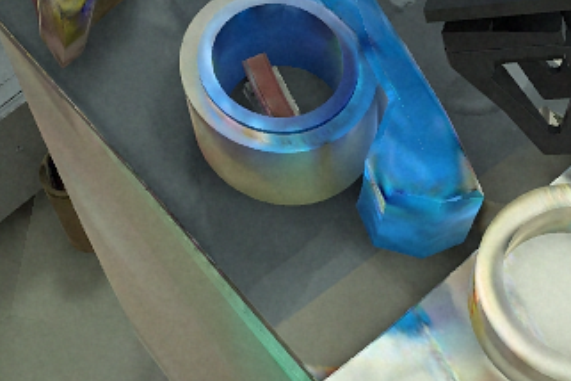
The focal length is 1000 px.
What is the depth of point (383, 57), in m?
0.50
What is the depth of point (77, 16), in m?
0.55
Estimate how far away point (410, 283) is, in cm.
49.4
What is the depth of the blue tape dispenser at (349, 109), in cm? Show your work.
Physical size ≈ 11.4 cm
Endpoints: (230, 185), (417, 67)
Size in pixels = √((417 − 230)² + (185 − 67)²) = 221 px
Distance from the camera = focal length × physical size ÷ size in pixels = 1000 × 11.4 ÷ 221 = 51.6 cm
